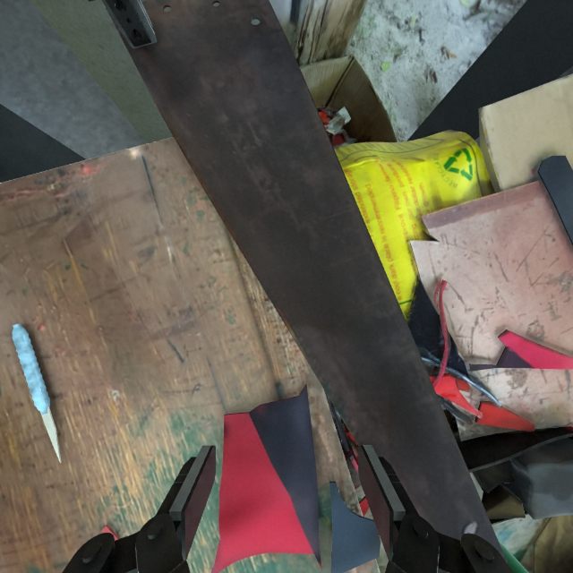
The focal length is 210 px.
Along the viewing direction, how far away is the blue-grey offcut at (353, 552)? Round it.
Estimated at 6 inches.
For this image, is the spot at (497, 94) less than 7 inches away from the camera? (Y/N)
N
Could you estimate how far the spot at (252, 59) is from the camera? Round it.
That's 7 inches.
